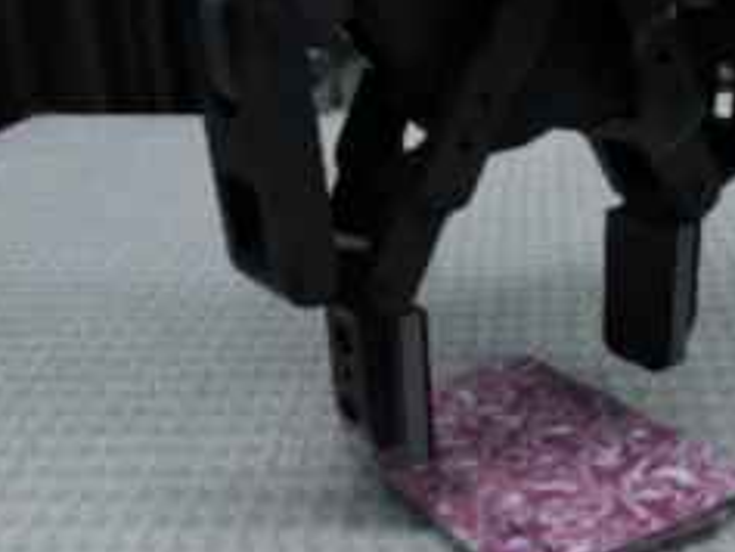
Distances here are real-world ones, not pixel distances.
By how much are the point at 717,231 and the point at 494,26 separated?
0.802ft

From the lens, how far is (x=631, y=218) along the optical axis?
0.27 m

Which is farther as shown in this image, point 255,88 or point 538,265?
point 538,265

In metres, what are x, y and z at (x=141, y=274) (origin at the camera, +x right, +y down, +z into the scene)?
(-0.085, 0.000, 0.421)

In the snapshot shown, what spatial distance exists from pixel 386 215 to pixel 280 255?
0.082 feet

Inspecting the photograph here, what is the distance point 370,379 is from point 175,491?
7.1 cm

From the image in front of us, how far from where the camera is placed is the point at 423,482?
261 mm

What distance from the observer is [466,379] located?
1.005 feet

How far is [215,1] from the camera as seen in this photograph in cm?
19.7

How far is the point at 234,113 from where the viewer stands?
210mm

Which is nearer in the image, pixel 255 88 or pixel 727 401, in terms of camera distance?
pixel 255 88

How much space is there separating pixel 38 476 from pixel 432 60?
15.1cm

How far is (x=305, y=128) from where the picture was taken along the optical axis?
20.1 centimetres

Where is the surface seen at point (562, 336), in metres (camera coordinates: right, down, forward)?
(0.059, 0.019, 0.345)

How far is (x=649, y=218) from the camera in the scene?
26.8cm

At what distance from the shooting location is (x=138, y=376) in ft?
1.10
